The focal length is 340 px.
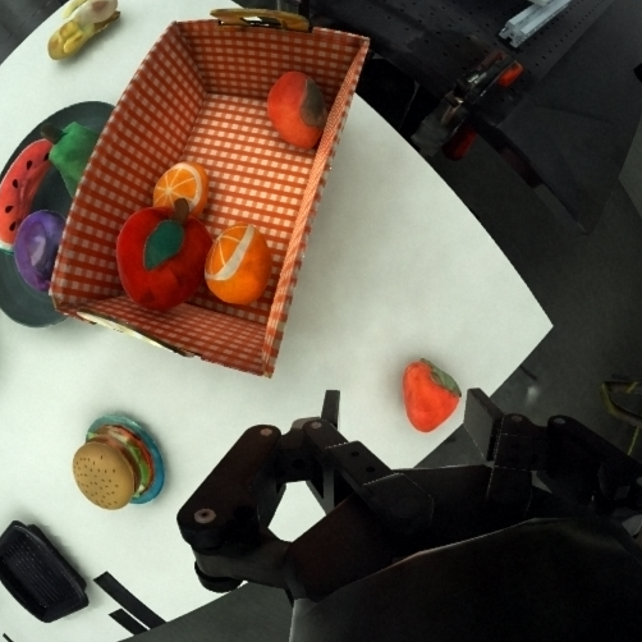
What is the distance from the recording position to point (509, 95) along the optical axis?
10.18 inches

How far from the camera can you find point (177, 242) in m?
0.220

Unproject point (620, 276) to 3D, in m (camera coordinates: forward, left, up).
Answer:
(1.064, -1.309, 0.191)

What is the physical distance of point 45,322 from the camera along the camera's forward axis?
0.857ft

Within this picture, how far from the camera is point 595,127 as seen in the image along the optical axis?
0.272m

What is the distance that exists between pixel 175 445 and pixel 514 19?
57.3 centimetres

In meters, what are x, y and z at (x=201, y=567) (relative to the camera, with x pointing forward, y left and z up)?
(0.068, 0.032, -0.064)

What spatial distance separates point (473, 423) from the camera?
0.474ft

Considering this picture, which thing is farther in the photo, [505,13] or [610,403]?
[610,403]

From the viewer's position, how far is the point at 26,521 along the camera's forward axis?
294 mm

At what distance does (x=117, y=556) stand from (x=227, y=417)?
0.863 feet

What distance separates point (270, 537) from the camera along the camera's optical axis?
0.244 ft

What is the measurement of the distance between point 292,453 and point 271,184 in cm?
24.3

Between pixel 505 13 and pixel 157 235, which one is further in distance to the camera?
pixel 505 13

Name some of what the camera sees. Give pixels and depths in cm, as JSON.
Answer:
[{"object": "plush strawberry", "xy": [434, 391], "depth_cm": 24.3}, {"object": "toy orange", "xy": [230, 253], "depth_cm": 23.5}, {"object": "small blue plate", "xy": [157, 464], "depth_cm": 28.5}]

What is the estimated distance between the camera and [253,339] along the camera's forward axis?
0.246 metres

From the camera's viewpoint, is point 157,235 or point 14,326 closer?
point 157,235

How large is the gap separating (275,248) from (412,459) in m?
0.232
